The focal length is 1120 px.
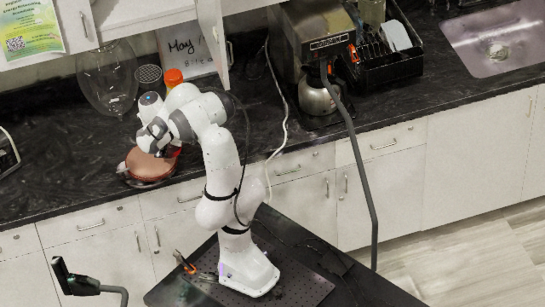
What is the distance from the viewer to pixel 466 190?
15.937 ft

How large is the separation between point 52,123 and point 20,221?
1.647 ft

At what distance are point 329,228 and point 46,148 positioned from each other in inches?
48.42

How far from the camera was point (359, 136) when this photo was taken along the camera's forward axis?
4.405 meters

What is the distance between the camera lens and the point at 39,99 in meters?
4.527

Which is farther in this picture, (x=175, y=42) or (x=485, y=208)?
(x=485, y=208)

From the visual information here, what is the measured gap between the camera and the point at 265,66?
4.565m

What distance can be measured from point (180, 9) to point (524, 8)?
1.636 m

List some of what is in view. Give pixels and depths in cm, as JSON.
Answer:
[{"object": "drawer", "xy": [76, 223], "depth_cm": 424.1}, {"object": "clear glass container", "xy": [117, 72], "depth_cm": 427.3}, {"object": "black holder", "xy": [383, 72], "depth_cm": 438.2}]

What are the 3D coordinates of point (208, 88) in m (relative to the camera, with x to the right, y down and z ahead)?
(-0.203, -0.205, 3.537)

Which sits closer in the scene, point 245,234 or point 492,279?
point 245,234

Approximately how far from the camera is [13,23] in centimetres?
386.4

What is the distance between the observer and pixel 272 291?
12.578 feet

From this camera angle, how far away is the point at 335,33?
4064mm

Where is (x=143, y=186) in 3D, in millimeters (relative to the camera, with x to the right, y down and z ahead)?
(-481, 122, 4184)

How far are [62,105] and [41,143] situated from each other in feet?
0.725

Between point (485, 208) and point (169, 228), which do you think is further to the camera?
point (485, 208)

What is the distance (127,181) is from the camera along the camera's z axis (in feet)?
13.807
